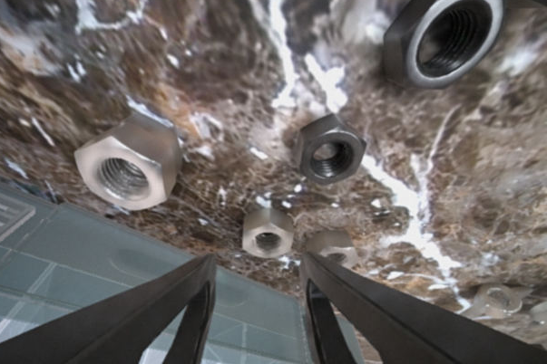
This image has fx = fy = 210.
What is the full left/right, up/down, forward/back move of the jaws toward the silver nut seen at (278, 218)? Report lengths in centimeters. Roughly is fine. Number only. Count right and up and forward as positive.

1, 2, 1

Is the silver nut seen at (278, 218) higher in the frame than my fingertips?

yes

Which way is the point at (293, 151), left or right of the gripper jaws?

right

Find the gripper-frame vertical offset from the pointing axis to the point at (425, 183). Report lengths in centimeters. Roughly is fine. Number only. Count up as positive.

4

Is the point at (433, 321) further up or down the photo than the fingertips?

down

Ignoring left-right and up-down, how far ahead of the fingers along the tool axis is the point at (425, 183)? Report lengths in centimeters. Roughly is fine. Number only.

1

